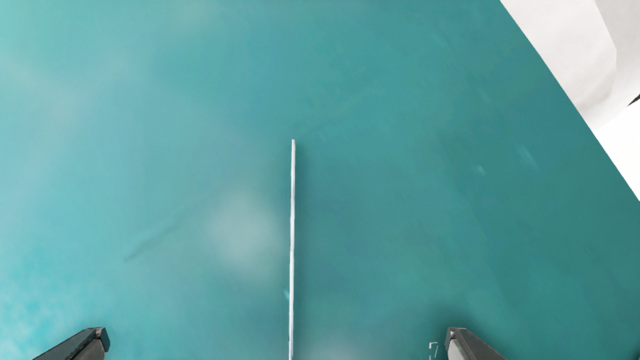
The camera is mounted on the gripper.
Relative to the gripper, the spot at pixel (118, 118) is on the left.
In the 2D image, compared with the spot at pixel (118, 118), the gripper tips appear lower.
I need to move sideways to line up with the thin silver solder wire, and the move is 0.2cm to the right.
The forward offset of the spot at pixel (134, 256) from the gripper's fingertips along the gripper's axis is 2.0cm.
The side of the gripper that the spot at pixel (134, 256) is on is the left.
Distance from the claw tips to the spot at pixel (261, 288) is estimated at 1.5cm.
